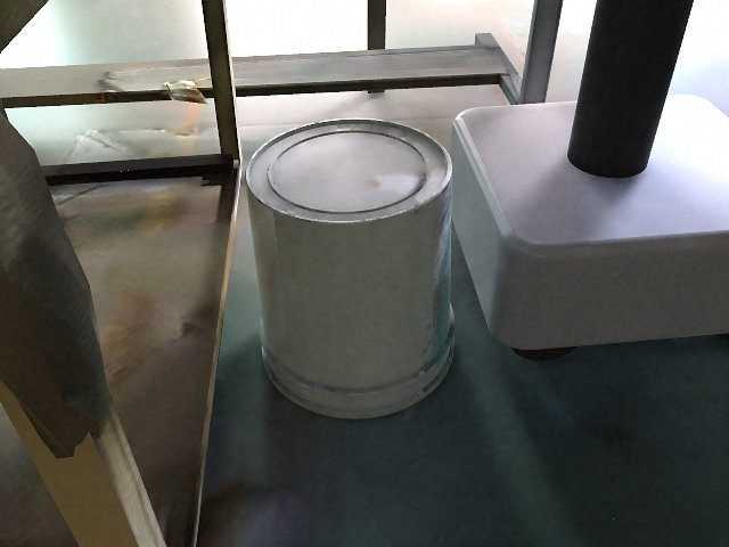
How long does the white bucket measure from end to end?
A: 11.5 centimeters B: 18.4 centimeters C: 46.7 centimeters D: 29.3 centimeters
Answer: C
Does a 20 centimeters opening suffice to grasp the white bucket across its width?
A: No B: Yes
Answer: A
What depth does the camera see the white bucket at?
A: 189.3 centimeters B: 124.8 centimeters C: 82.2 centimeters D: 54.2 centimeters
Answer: C
